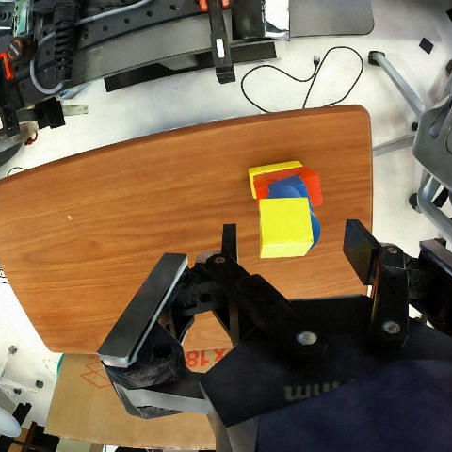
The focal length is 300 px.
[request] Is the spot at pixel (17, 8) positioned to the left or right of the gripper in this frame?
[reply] left
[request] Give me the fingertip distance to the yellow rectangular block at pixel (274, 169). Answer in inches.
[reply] 6.5
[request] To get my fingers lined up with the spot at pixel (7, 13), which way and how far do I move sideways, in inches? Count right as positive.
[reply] -12.1
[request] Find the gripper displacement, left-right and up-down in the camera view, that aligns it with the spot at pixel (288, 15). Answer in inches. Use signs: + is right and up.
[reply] (0.9, 6.7)
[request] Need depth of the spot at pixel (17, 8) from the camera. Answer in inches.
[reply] 8.9
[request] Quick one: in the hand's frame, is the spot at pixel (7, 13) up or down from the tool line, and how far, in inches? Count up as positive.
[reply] 8.4
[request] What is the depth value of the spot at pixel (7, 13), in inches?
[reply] 9.2
